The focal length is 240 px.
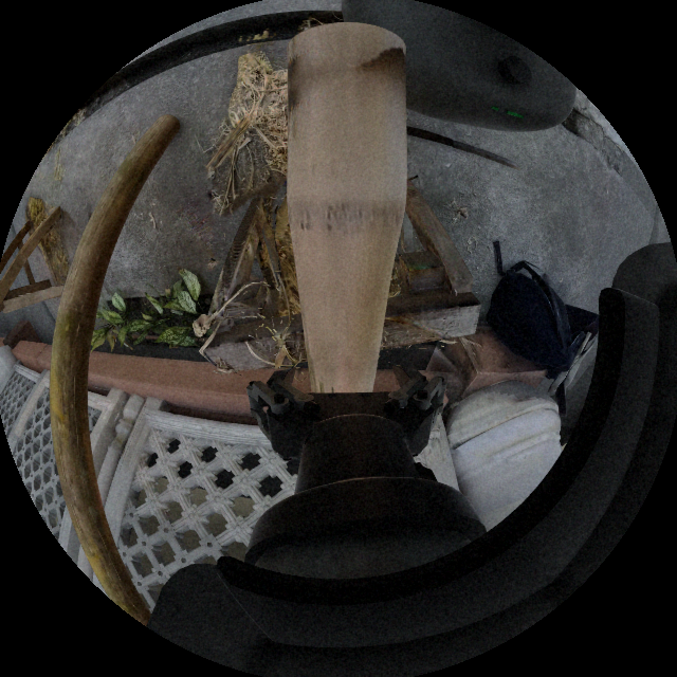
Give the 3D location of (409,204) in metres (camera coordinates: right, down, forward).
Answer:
(0.137, -0.257, 0.396)

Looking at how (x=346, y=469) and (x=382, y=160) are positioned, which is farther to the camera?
(x=382, y=160)

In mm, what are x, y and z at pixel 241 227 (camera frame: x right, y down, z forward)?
(-214, -244, 459)

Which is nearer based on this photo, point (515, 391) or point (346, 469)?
point (346, 469)

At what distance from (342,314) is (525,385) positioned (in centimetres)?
77.3

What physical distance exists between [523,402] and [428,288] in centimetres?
53.0

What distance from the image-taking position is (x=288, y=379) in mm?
195

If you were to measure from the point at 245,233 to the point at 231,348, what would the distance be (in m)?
0.273

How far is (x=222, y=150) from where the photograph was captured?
1.468 feet

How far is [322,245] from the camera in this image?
0.142m

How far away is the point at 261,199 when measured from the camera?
55.7 centimetres

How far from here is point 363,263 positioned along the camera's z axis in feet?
0.490

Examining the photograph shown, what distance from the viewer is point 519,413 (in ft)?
1.681

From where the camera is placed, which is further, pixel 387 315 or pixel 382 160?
pixel 387 315

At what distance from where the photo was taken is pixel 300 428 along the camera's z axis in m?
0.107

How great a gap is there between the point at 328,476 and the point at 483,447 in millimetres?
681

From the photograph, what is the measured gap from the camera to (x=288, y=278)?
547mm
